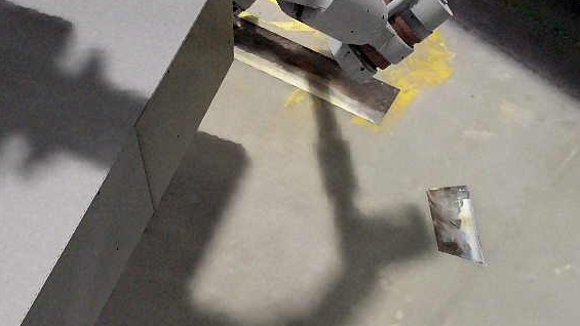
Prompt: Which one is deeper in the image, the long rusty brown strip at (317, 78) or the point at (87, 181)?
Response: The long rusty brown strip at (317, 78).

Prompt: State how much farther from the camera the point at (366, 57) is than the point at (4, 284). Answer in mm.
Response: 157 millimetres.

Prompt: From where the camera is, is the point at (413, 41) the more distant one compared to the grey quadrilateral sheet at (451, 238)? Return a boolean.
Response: False

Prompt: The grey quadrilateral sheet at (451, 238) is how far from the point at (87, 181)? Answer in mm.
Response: 638 millimetres.

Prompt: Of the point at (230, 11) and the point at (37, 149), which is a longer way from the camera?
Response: The point at (230, 11).

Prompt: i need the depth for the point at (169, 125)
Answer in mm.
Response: 969 millimetres.

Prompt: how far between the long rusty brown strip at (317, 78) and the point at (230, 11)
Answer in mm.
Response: 367 millimetres.

